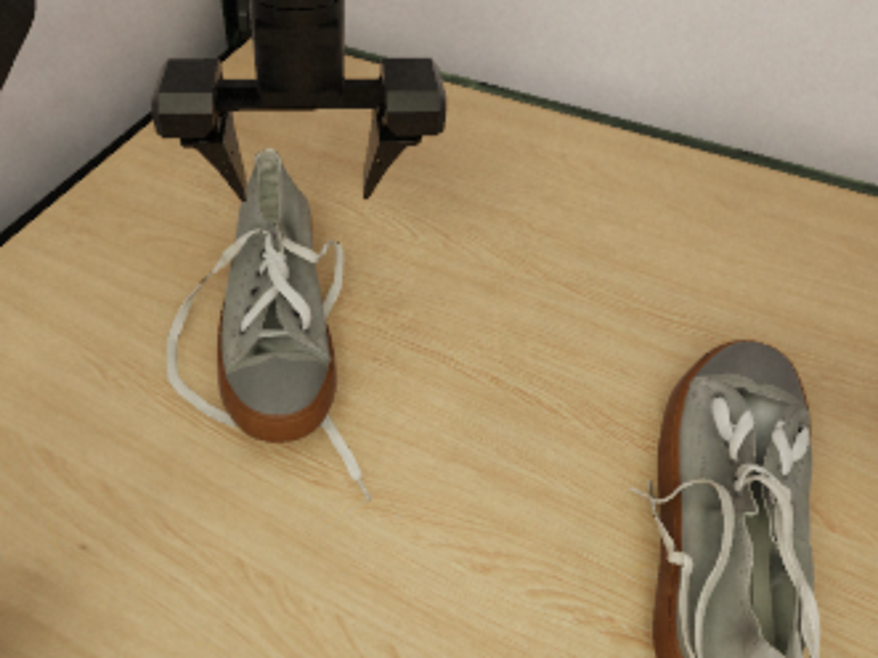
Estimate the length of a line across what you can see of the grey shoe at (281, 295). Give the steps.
Physical size ≈ 7.2 cm
Opposite edges: (226, 295), (320, 295)
Apparent size = 320 − 226 = 94 px
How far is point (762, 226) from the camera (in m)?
0.651
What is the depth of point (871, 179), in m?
0.693
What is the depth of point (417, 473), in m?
0.482
